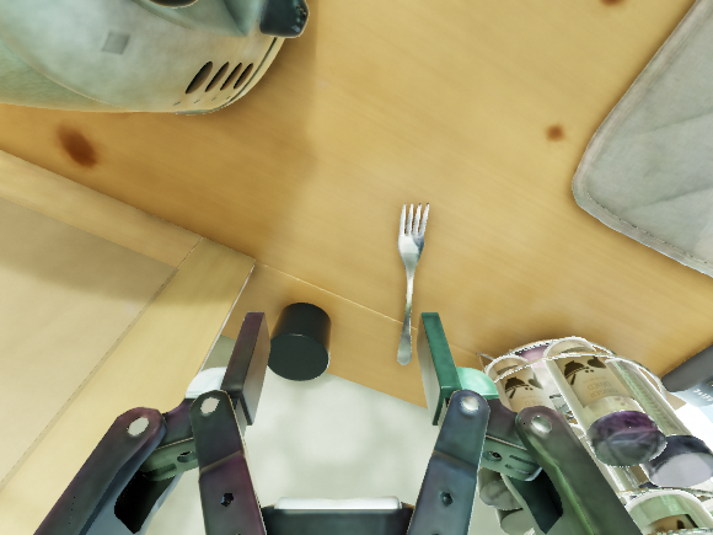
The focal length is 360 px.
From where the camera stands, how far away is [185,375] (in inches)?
7.97

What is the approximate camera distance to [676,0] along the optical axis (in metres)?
0.203

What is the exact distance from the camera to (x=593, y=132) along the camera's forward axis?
9.50 inches

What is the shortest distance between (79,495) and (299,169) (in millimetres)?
219

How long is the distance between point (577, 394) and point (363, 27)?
29.7 cm

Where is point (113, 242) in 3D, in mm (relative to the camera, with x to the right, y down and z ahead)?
(-169, -17, 245)

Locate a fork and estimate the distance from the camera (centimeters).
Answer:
(414, 241), 28.6 centimeters

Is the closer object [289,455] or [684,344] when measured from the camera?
[289,455]

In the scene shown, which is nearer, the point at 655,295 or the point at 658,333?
the point at 655,295

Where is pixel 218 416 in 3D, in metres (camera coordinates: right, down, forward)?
(-0.040, 0.042, 0.101)

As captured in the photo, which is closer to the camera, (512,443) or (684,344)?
(512,443)

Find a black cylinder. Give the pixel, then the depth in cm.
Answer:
(293, 343), 29.3 cm

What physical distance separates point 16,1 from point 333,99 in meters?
0.180

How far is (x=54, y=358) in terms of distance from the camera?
17.7 centimetres

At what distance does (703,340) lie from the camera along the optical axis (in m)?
0.334

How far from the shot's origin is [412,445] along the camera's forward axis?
37.8cm

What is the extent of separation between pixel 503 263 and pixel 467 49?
0.532 ft

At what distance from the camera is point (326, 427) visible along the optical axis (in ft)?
1.134

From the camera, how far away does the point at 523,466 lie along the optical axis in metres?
0.105
